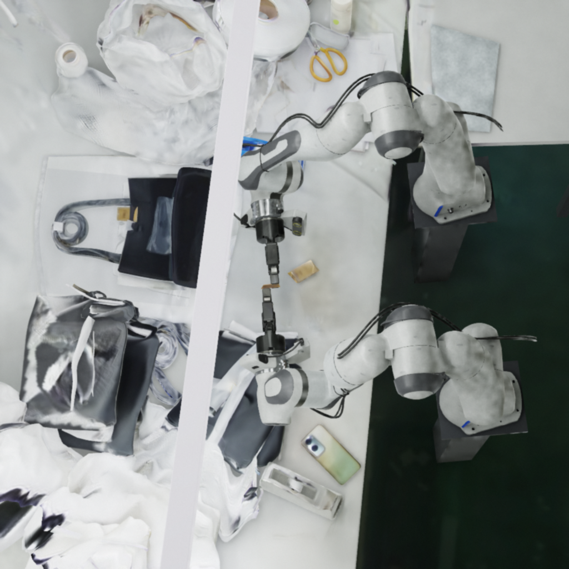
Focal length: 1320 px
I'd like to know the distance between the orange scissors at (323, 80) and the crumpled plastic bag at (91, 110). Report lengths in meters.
0.69
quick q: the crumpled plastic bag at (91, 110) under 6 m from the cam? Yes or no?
yes
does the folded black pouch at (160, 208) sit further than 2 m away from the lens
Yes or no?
yes
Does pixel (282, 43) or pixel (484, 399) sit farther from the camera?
pixel (282, 43)
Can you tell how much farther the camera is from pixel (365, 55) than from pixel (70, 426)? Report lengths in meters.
0.54
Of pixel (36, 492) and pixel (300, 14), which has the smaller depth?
pixel (36, 492)
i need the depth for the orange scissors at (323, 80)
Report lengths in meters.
3.89
